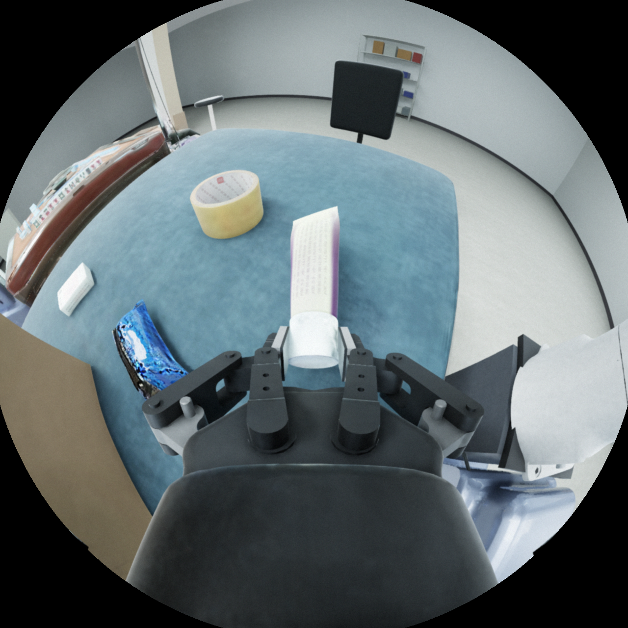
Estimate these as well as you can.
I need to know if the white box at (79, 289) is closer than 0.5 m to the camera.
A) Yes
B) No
A
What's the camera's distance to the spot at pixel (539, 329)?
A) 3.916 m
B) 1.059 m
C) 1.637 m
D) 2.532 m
B
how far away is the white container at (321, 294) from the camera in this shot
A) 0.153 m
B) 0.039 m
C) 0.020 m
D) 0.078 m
A
